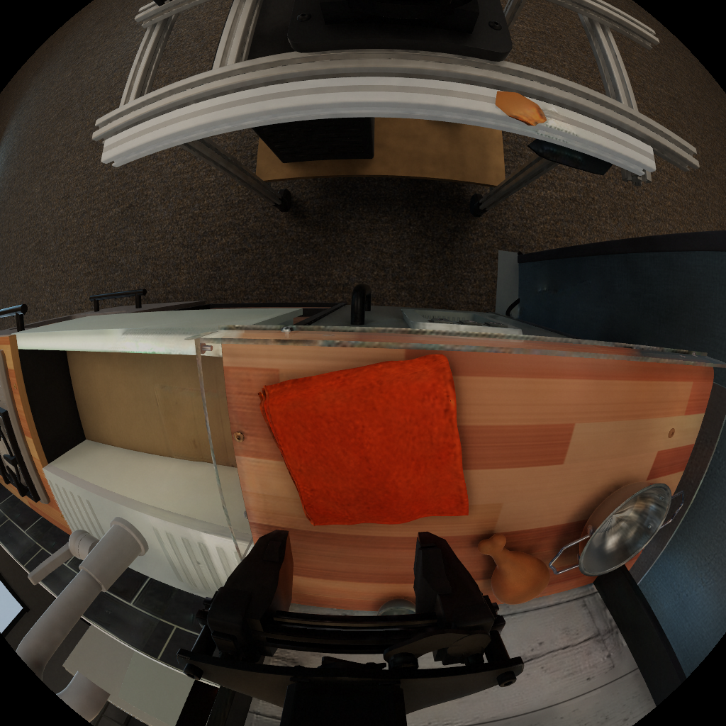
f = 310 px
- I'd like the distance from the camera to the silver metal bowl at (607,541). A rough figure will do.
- 19 cm.
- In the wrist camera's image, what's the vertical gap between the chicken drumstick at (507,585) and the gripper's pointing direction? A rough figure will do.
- Down by 9 cm.
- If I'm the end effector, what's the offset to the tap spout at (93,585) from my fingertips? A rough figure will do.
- Left by 23 cm, down by 12 cm and forward by 2 cm.
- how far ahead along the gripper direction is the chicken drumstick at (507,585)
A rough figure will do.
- 5 cm.
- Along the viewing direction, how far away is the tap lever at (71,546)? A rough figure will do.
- 17 cm.
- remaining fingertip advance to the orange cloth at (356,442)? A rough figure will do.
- 6 cm.
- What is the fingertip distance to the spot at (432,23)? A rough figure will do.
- 28 cm.
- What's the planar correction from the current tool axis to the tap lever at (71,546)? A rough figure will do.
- Left by 29 cm and down by 11 cm.
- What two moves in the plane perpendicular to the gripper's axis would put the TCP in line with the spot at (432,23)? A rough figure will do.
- Right by 4 cm and up by 27 cm.
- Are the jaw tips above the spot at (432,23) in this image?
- No.
